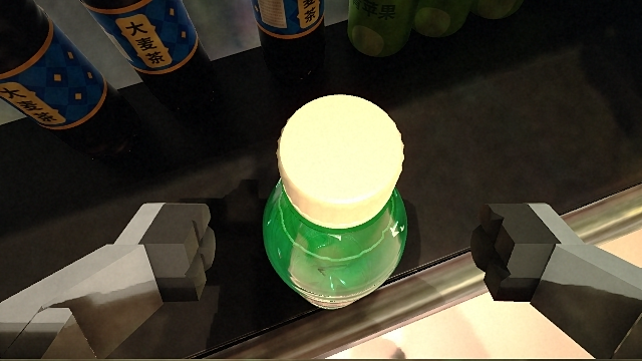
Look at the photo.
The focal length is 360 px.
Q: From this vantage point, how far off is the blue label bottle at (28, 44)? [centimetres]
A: Roughly 21.9 centimetres.
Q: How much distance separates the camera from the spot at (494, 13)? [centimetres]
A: Roughly 38.3 centimetres from the viewpoint.
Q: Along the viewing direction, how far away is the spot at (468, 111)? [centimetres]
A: Somewhere near 35.8 centimetres.
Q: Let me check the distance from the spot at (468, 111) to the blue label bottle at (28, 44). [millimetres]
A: It's about 353 millimetres.
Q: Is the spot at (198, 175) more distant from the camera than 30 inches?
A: no
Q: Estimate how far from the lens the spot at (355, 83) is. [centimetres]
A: Looks like 37.3 centimetres.
